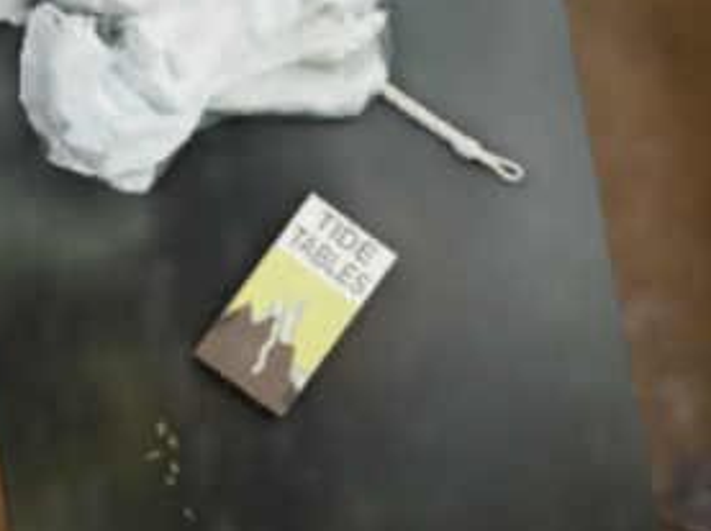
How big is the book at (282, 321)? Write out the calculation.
Physical size ≈ 17.1 cm
Opposite edges: (236, 386), (353, 225)
Apparent size = sqrt((353 - 236)^2 + (386 - 225)^2) = 199 px
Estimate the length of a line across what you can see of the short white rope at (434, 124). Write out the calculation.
Physical size ≈ 14.6 cm
Opposite edges: (380, 90), (521, 179)
Apparent size = sqrt((521 - 380)^2 + (179 - 90)^2) = 167 px
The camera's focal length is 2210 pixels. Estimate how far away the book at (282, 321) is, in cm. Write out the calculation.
Depth = focal length * physical size / apparent size = 2210 * 17.1 / 199 = 189.9 cm
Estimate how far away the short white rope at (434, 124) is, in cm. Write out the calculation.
Depth = focal length * physical size / apparent size = 2210 * 14.6 / 167 = 193.2 cm
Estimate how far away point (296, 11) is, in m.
1.86
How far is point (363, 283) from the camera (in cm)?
190.1
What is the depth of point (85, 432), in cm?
187.9
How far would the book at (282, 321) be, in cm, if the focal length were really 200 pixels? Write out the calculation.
Depth = focal length * physical size / apparent size = 200 * 17.1 / 199 = 17.2 cm
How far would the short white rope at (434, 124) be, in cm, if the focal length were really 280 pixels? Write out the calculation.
Depth = focal length * physical size / apparent size = 280 * 14.6 / 167 = 24.5 cm
